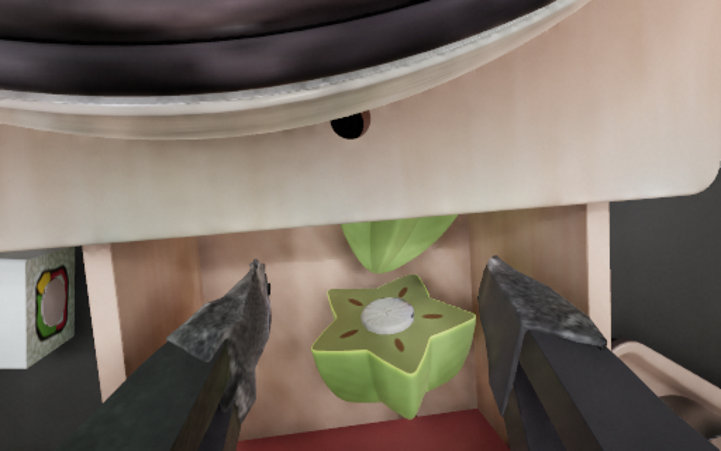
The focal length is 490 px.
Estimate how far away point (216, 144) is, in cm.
8.8
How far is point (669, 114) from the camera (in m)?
0.098
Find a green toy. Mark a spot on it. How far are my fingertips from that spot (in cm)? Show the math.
Where the fingertips would meet: pixel (374, 281), depth ≈ 12.1 cm
Green toy: pixel (410, 351), depth ≈ 15.0 cm
Forward = object depth - fingertip depth = 15.0 - 12.1 = 2.9 cm
Right of the fingertips ≈ 1.2 cm
Down from the fingertips ≈ 2.5 cm
Distance = √(forward² + right² + down²) = √(2.9² + 1.2² + 2.5²) = 4.0 cm
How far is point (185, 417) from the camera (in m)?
0.074
